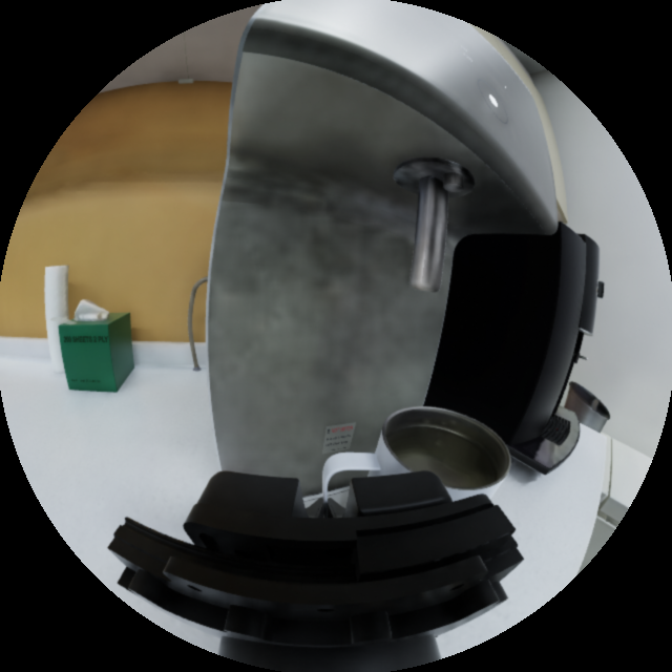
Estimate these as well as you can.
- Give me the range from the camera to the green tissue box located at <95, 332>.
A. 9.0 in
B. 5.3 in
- A.
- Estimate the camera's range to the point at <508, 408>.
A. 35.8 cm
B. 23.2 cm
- B.
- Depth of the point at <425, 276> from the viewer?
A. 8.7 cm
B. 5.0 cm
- A.
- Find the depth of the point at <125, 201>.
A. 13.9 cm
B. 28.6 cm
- B.
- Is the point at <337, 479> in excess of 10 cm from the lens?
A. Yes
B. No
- A.
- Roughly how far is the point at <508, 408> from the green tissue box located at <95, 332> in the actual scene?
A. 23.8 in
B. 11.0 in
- A.
